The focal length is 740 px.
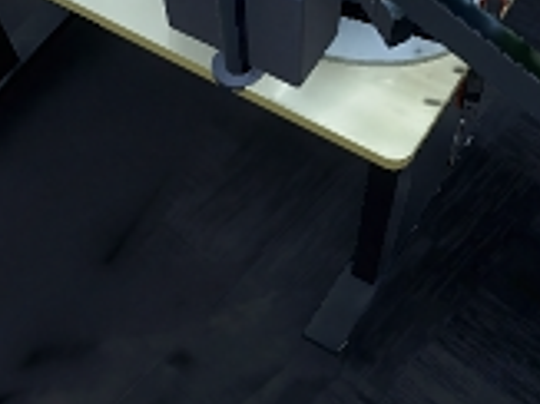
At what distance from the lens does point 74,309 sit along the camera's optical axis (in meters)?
1.543

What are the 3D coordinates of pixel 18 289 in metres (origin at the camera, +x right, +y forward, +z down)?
(-0.528, 1.570, 0.189)

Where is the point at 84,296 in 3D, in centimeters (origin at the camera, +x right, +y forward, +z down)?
(-38.7, 155.7, 20.1)

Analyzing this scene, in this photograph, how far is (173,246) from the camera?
1.608 metres

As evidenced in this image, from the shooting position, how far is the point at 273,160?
1708mm

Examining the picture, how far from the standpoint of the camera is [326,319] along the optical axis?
55.82 inches

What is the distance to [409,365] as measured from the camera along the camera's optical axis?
4.778ft

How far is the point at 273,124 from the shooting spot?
1.757 m

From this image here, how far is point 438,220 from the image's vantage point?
1.618 metres

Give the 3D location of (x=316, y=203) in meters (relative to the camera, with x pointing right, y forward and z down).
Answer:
(0.104, 1.649, 0.008)

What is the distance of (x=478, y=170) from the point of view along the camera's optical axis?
5.503ft

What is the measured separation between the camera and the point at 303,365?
4.805ft
